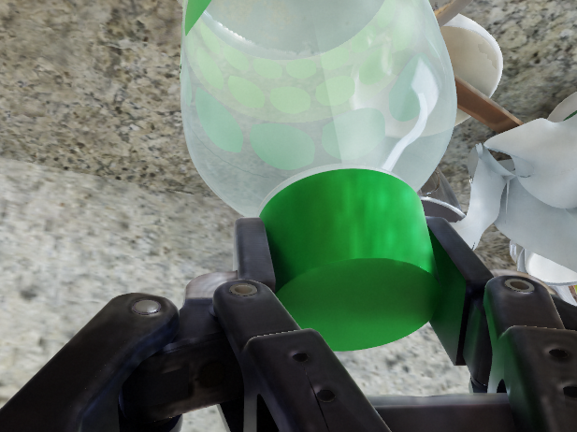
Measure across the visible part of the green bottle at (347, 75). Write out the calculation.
Actual span ≈ 7.5 cm
Edge pixels: (180, 75), (453, 75)
Apparent span = 453 - 180 = 273 px
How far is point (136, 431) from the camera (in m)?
0.119
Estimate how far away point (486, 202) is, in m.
0.639
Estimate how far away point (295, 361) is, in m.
0.094
